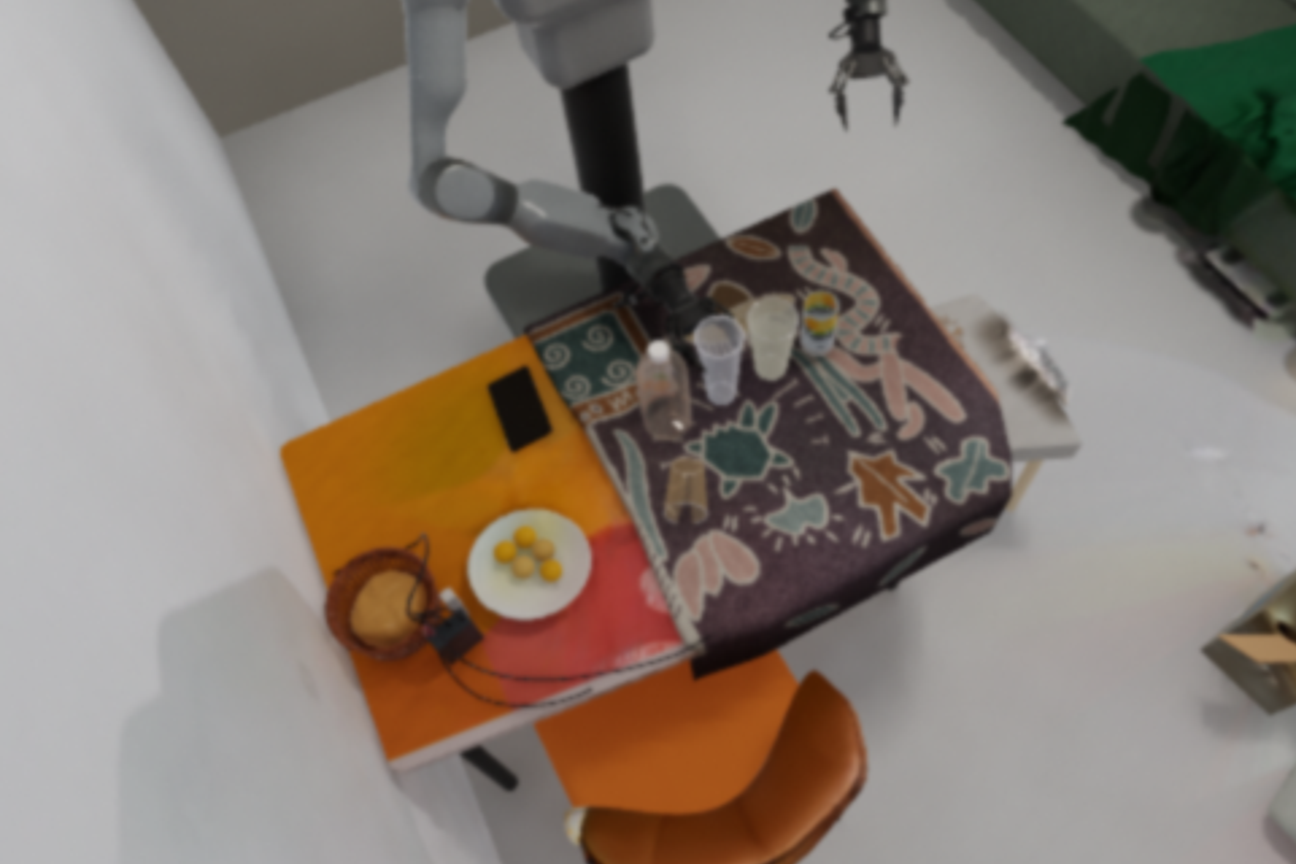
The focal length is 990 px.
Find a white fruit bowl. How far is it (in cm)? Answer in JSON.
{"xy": [487, 573], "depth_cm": 161.4}
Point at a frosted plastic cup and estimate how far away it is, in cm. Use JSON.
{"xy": [708, 341], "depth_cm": 164.1}
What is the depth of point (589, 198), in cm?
168.8
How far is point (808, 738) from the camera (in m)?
1.447
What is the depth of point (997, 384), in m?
2.031
